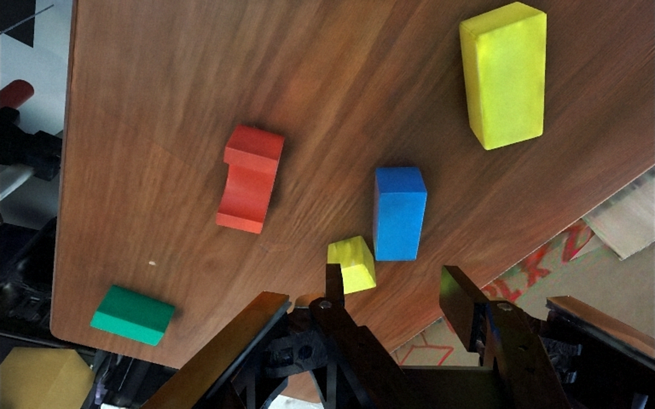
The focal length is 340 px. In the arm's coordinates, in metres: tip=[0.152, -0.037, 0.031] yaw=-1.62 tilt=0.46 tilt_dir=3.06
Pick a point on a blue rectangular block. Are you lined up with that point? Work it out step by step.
Blue rectangular block: at (405, 218)
Where the gripper would land: (378, 208)
Gap right in the image: about 0.017 m
Gap up in the image: about -0.007 m
Image right, in the arm's axes = (cos(yaw), sin(yaw)) = (cos(-1.62), sin(-1.62)) = (-0.049, -0.999)
Image up, in the arm's axes = (-sin(yaw), cos(yaw)) = (0.999, -0.049)
Move = gap right * image right + gap up * image up = 0.017 * (-0.049, -0.999) + (-0.007) * (0.999, -0.049) = (-0.008, -0.017) m
New position = tip + move = (0.152, -0.037) + (-0.008, -0.017) = (0.144, -0.054) m
Distance to move = sqrt((-0.008)^2 + (-0.017)^2) = 0.019 m
Lined up (within 0.02 m)? 0.019 < 0.02, so yes
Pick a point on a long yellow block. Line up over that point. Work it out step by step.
Long yellow block: at (497, 55)
Where the gripper would land: (378, 208)
Gap right in the image: about 0.043 m
Gap up in the image: about 0.091 m
Image right, in the arm's axes = (cos(yaw), sin(yaw)) = (cos(-1.62), sin(-1.62)) = (-0.049, -0.999)
Image up, in the arm's axes = (-sin(yaw), cos(yaw)) = (0.999, -0.049)
Move = gap right * image right + gap up * image up = 0.043 * (-0.049, -0.999) + 0.091 * (0.999, -0.049) = (0.089, -0.047) m
New position = tip + move = (0.152, -0.037) + (0.089, -0.047) = (0.241, -0.084) m
Distance to move = sqrt(0.089^2 + (-0.047)^2) = 0.101 m
Already lined up (within 0.02 m)? 0.101 >= 0.02, so no
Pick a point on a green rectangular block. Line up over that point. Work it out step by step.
Green rectangular block: at (125, 304)
Where the gripper would land: (378, 208)
Gap right in the image: about -0.212 m
Gap up in the image: about -0.130 m
Image right, in the arm's axes = (cos(yaw), sin(yaw)) = (cos(-1.62), sin(-1.62)) = (-0.049, -0.999)
Image up, in the arm's axes = (-sin(yaw), cos(yaw)) = (0.999, -0.049)
Move = gap right * image right + gap up * image up = -0.212 * (-0.049, -0.999) + (-0.130) * (0.999, -0.049) = (-0.119, 0.218) m
New position = tip + move = (0.152, -0.037) + (-0.119, 0.218) = (0.033, 0.181) m
Distance to move = sqrt((-0.119)^2 + 0.218^2) = 0.248 m
Already lined up (within 0.02 m)? 0.248 >= 0.02, so no
